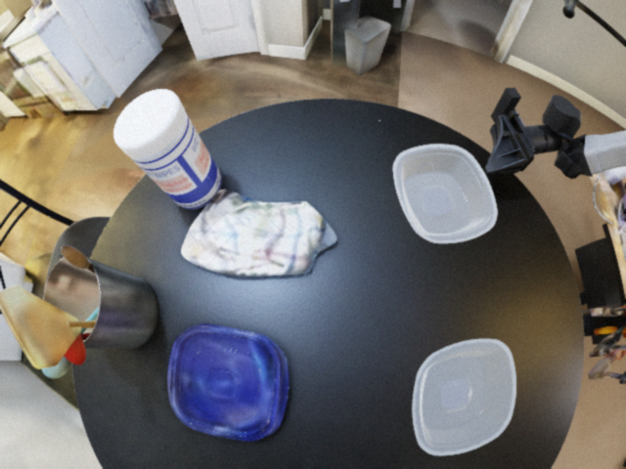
1. The white checked cloth at (x=237, y=248): how wide?
roughly 12.5 centimetres
2. How far off is the brown wooden spatula at (x=39, y=341) from whoever took this picture?
roughly 17.7 centimetres
3. Tell me the distance from the viewpoint to the blue lid at (x=232, y=371).
roughly 39.9 centimetres
4. So how far away from us is the white checked cloth at (x=237, y=248) in this picture?
roughly 44.2 centimetres
